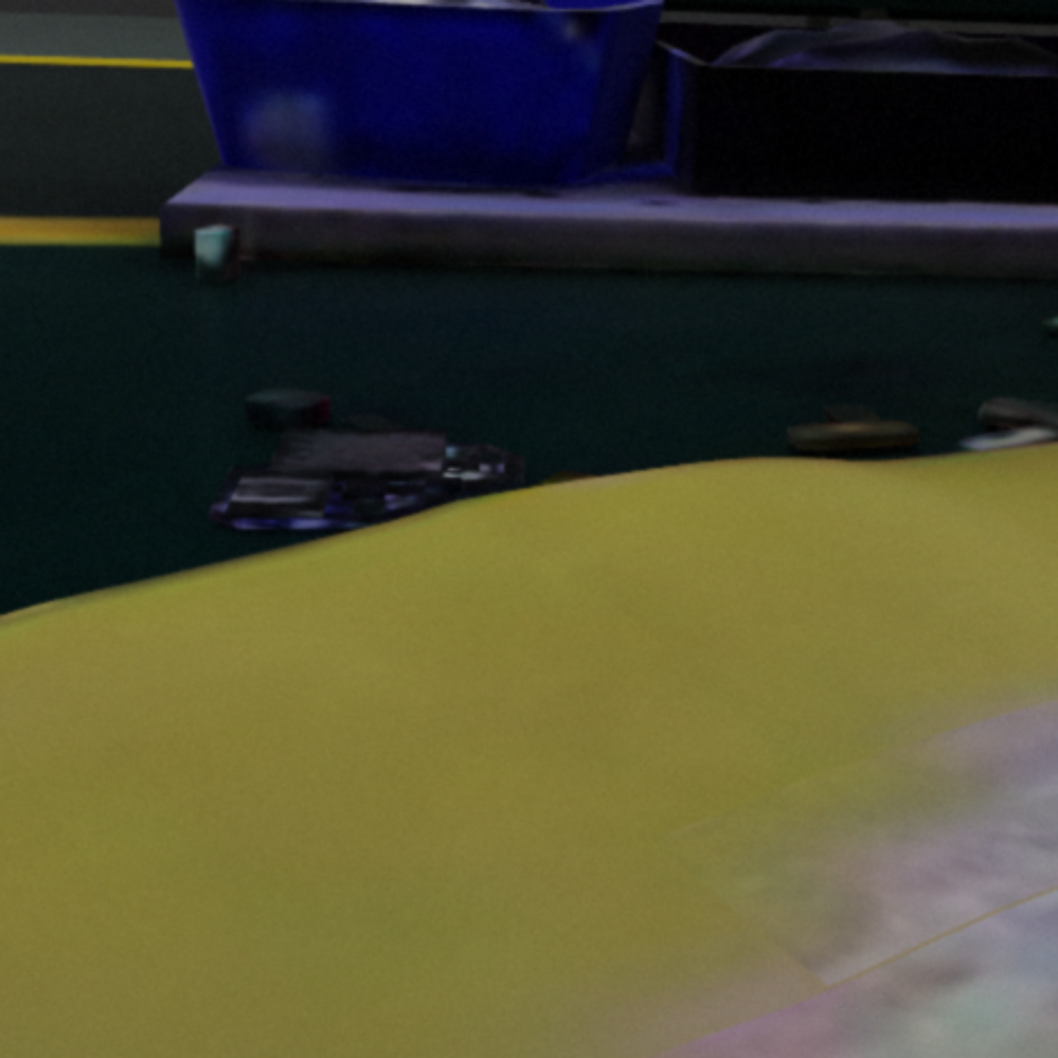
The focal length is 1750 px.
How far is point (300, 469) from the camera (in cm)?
20.6
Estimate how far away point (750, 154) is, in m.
0.381
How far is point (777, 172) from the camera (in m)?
0.383
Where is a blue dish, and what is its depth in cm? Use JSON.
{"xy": [269, 113], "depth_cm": 38.2}
